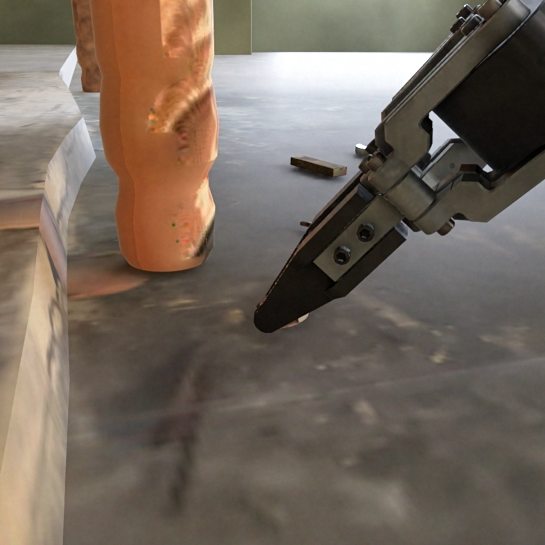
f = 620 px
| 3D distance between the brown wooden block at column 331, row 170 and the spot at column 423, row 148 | 34.6cm. |
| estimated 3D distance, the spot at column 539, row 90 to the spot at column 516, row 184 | 2.5cm. |
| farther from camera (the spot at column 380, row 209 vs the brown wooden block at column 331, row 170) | The brown wooden block at column 331, row 170. |
